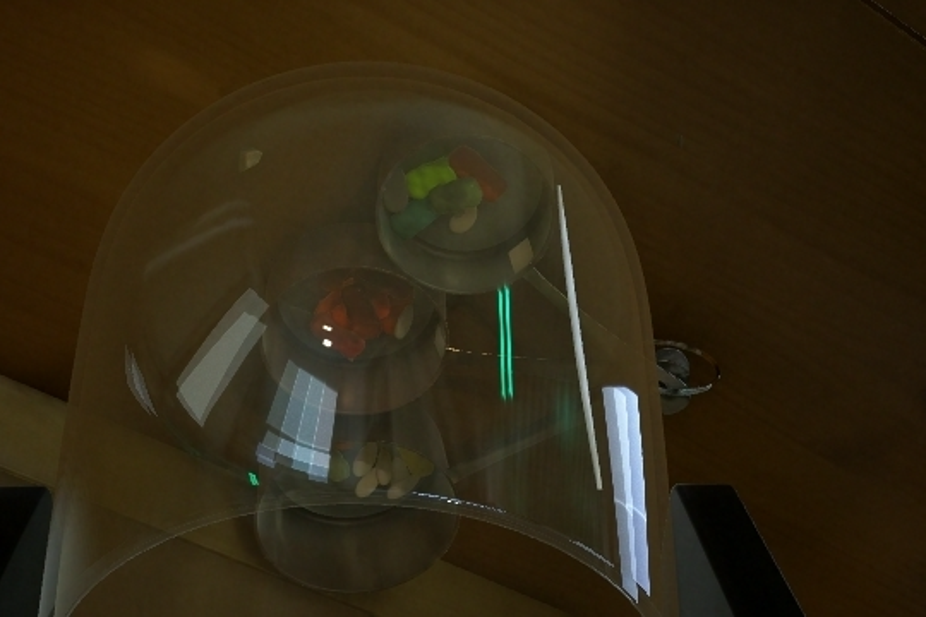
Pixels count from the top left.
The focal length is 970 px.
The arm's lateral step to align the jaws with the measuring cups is 4.4 inches to the right.
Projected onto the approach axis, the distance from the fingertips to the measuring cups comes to 8.4 inches.
